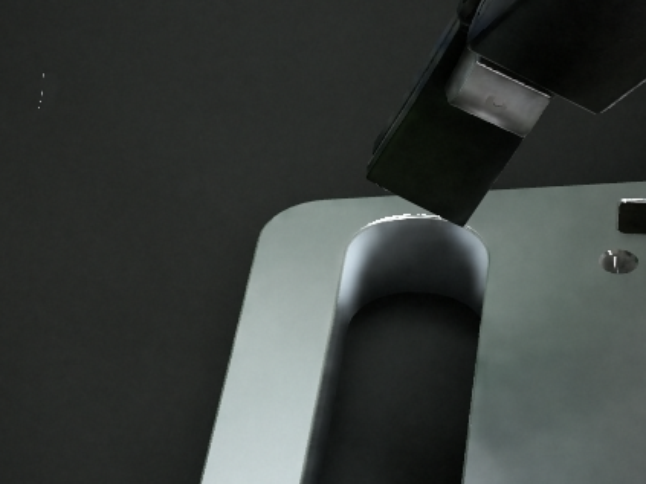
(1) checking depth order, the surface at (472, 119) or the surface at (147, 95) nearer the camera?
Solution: surface at (472, 119)
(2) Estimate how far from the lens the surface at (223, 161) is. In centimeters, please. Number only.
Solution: 57.6
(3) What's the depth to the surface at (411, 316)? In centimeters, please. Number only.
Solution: 53.1
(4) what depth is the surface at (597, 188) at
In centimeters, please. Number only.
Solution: 53.0
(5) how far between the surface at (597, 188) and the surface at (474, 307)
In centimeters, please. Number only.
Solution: 3.6
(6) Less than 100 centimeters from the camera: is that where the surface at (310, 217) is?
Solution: Yes
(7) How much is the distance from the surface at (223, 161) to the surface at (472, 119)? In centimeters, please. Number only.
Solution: 11.9
